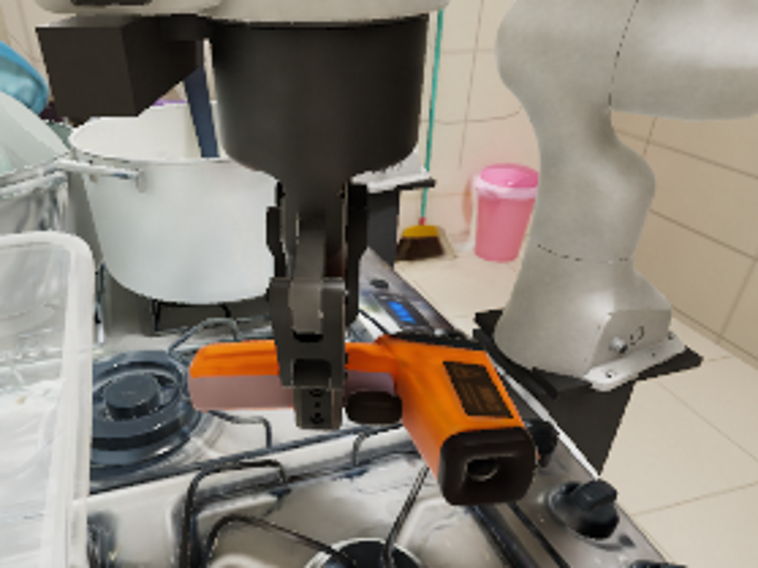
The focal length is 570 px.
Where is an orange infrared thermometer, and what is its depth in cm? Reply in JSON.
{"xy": [411, 387], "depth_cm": 25.4}
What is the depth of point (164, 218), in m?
0.543
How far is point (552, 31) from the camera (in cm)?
52.2
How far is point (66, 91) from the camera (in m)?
0.173
